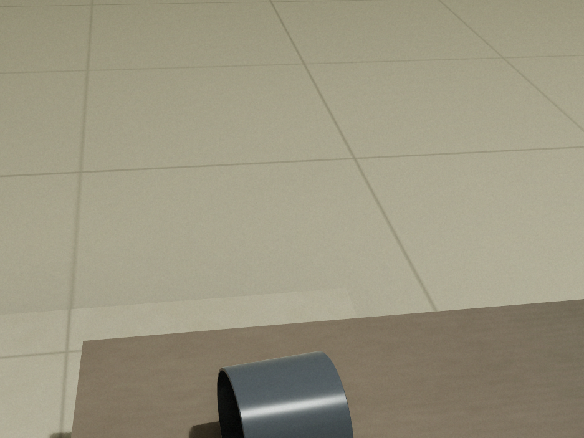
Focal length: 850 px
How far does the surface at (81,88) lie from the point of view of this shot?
About 159.1 cm.

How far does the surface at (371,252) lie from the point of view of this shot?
The camera is 113.8 cm from the surface at (371,252).

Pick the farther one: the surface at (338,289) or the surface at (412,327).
That would be the surface at (338,289).

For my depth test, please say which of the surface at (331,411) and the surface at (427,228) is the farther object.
The surface at (427,228) is further away.

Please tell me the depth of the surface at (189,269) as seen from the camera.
Approximately 108.9 cm.

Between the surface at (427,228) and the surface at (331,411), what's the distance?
Just about 67.9 cm.

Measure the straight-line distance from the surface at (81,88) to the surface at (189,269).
That's roughly 64.4 cm.

